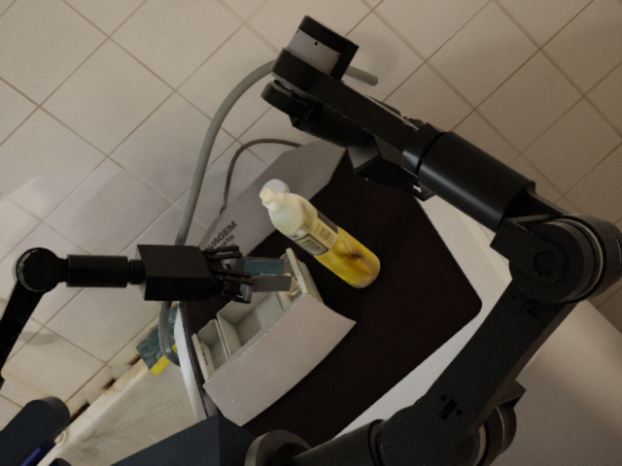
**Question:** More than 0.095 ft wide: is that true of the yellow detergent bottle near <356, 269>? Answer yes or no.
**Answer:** yes

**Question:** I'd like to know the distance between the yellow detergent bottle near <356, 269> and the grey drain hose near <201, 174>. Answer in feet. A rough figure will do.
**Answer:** 1 ft

